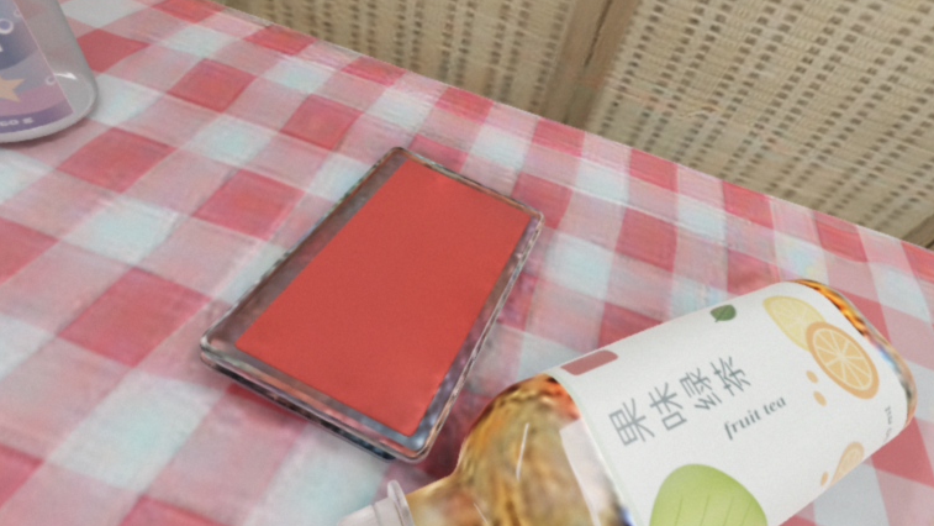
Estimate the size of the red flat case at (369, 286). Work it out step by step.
Physical size ≈ 12.2 cm
Endpoints: (303, 418), (433, 161)
Size in pixels = √((433 - 303)² + (418 - 161)²) = 288 px
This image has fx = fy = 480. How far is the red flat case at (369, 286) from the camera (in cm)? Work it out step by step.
Depth = focal length · physical size / size in pixels = 480 · 12.2 / 288 = 20.3 cm
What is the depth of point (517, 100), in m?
0.62
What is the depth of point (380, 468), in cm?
15.8
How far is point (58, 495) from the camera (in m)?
0.14
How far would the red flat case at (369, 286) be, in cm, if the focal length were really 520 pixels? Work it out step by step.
Depth = focal length · physical size / size in pixels = 520 · 12.2 / 288 = 22.0 cm
